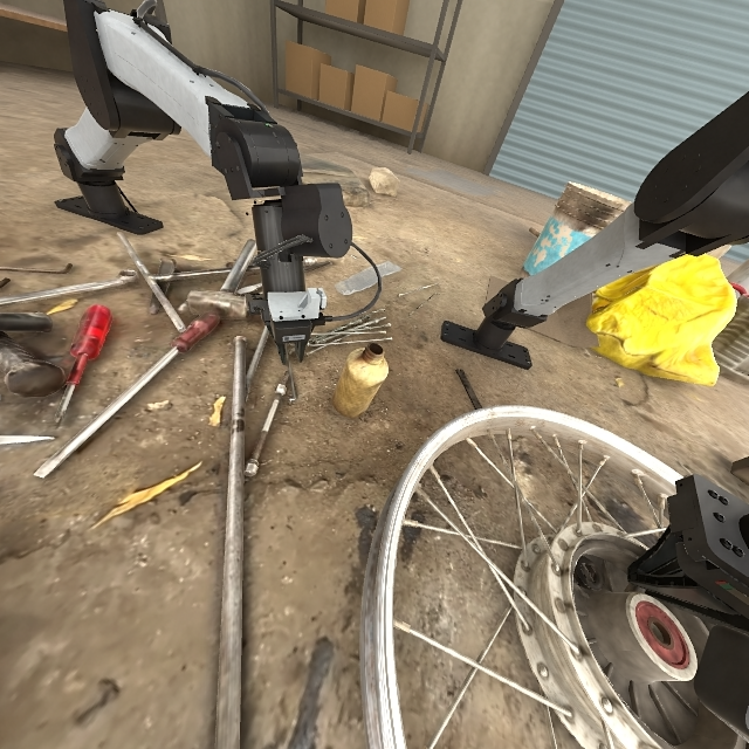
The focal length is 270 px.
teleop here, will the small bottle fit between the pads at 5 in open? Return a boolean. true
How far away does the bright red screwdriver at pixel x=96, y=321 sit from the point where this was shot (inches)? 14.3 in
